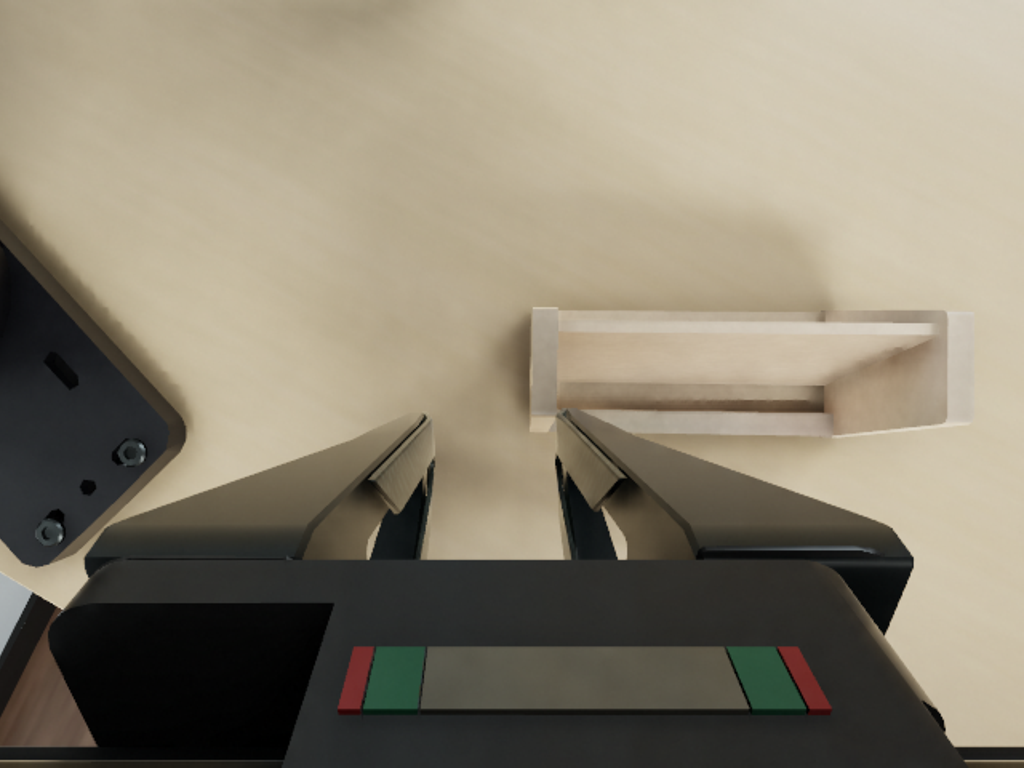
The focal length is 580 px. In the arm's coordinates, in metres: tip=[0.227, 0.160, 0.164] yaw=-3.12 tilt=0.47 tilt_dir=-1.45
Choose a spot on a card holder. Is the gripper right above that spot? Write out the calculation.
Card holder: at (780, 362)
Going straight down, the gripper lands at: (506, 425)
Gap right in the picture ≈ 0.080 m
Gap up in the picture ≈ 0.020 m
Picture right, in the arm's axes = (cos(yaw), sin(yaw)) = (cos(-3.12), sin(-3.12)) = (-1.000, -0.022)
Picture up, in the arm's axes = (-sin(yaw), cos(yaw)) = (0.022, -1.000)
Move = gap right · picture right + gap up · picture up = 0.080 · (-1.000, -0.022) + 0.020 · (0.022, -1.000) = (-0.080, -0.022) m
Target = tip + move = (0.227, 0.160) + (-0.080, -0.022) = (0.147, 0.138) m
Length of the move = √((-0.080)² + (-0.022)²) = 0.083 m
Lined up (within 0.02 m)? 0.083 ≥ 0.02, so no
